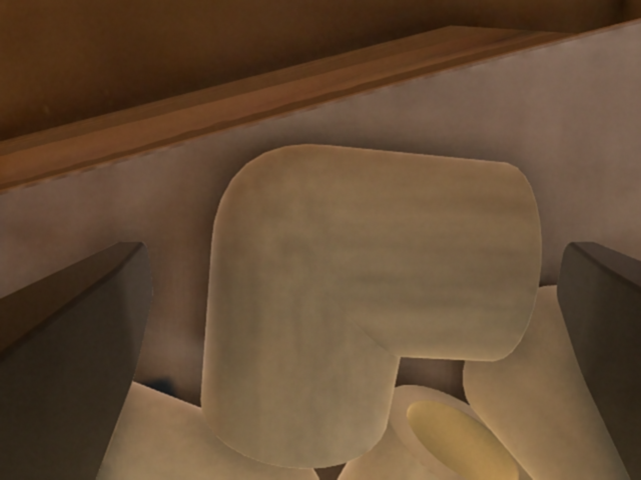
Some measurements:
The z-distance from the camera to the spot at x=195, y=43 is 22.3cm.
Checking the spot at x=102, y=26 against the spot at x=259, y=94, the one with less depth is the spot at x=259, y=94.
Measured point to point, the spot at x=102, y=26 and the spot at x=154, y=413 are 15.2cm apart.
In terms of distance to the camera, between the spot at x=414, y=247 and the spot at x=509, y=54 the larger belongs to the spot at x=509, y=54.
In the real scene, the spot at x=509, y=54 and the spot at x=252, y=203 are separated by 5.6cm, point to point.
The z-distance from the camera to the spot at x=252, y=203 is 9.2cm.
The distance separating the spot at x=195, y=43 and the spot at x=259, y=94 is roughly 6.3cm.
The spot at x=154, y=413 appears at a camera distance of 11.2cm.
